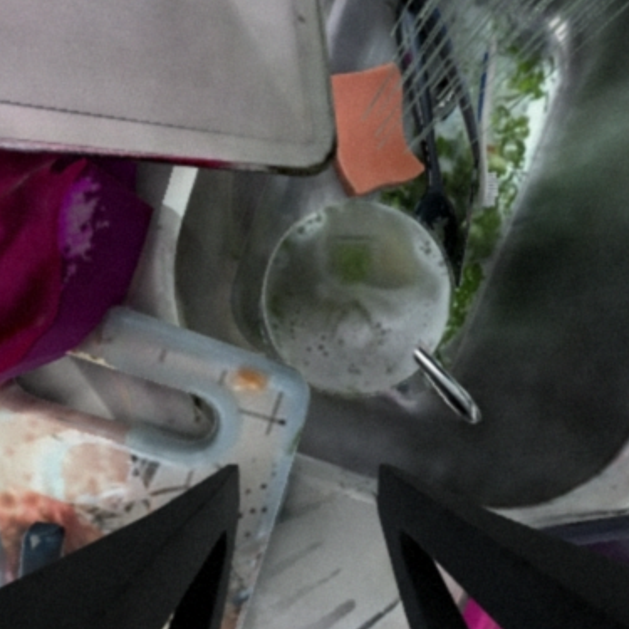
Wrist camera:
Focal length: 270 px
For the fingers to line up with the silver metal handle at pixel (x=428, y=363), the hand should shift 4.7 inches right.
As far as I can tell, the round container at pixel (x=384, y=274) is 9.6 inches from the camera.
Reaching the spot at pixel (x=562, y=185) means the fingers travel 10.5 inches right, 6.3 inches up and 8.4 inches forward.
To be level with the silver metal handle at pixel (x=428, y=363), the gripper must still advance 6.8 inches.
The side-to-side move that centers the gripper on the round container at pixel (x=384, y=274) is 3.1 inches right.
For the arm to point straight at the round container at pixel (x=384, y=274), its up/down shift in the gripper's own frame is 2.7 inches up.
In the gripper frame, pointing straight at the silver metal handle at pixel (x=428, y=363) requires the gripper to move down.
